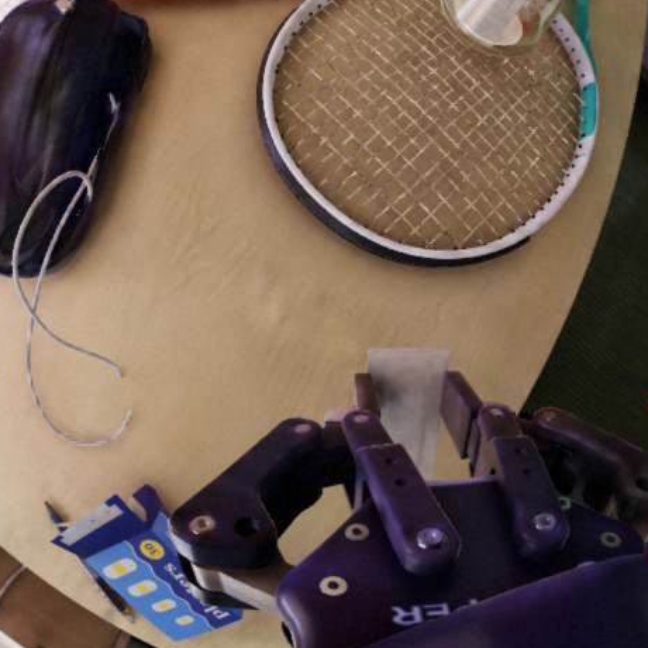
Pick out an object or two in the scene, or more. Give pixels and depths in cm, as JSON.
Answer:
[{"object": "glass", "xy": [472, 13], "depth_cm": 21.4}]

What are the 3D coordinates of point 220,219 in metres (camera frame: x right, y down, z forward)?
(-0.074, -0.074, 0.265)

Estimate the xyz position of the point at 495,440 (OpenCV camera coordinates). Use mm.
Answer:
(47, 33, 100)

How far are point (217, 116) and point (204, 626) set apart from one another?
0.40 metres

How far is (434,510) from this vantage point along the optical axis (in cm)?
7.4

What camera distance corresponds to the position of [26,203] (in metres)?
0.20

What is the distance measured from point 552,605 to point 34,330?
0.34 m

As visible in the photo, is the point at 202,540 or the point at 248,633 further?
the point at 248,633

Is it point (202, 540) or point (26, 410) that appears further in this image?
point (26, 410)

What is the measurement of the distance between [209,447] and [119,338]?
10.3cm

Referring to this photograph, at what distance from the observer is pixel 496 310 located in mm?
291

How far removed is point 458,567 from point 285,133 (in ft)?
0.88

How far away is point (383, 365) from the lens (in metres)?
0.16

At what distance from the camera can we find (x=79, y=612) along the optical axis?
0.42 meters

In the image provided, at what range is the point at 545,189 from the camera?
0.961ft

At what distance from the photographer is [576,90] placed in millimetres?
295

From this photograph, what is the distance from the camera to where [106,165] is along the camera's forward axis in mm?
233

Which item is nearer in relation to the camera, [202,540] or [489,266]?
[202,540]
